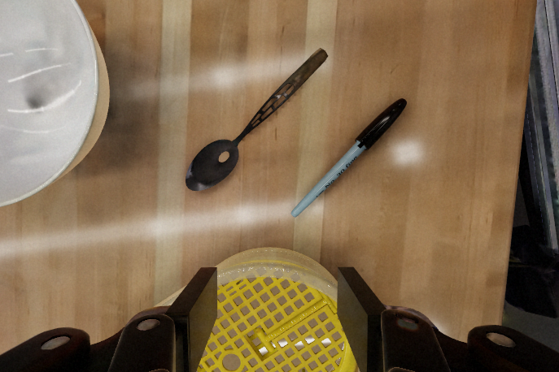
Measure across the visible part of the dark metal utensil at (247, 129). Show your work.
Physical size ≈ 17.5 cm
Edge pixels: (188, 188), (325, 52)
Size in the image = √((325 − 188)² + (188 − 52)²) = 193 px
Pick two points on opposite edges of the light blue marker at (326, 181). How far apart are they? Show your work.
Physical size ≈ 8.5 cm
Edge pixels: (294, 216), (358, 147)
Size in the image = √((358 − 294)² + (216 − 147)²) = 94 px
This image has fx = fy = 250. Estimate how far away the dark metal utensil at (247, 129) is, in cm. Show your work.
Distance = focal length × physical size / size in the image = 250 × 17.5 / 193 = 22.7 cm
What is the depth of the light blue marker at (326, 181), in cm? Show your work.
Distance = focal length × physical size / size in the image = 250 × 8.5 / 94 = 22.6 cm
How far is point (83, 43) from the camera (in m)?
0.197
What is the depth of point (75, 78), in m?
0.224
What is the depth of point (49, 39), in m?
0.210
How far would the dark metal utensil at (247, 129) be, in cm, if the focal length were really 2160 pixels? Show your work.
Distance = focal length × physical size / size in the image = 2160 × 17.5 / 193 = 195.9 cm
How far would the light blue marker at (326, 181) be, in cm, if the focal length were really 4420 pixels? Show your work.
Distance = focal length × physical size / size in the image = 4420 × 8.5 / 94 = 399.7 cm
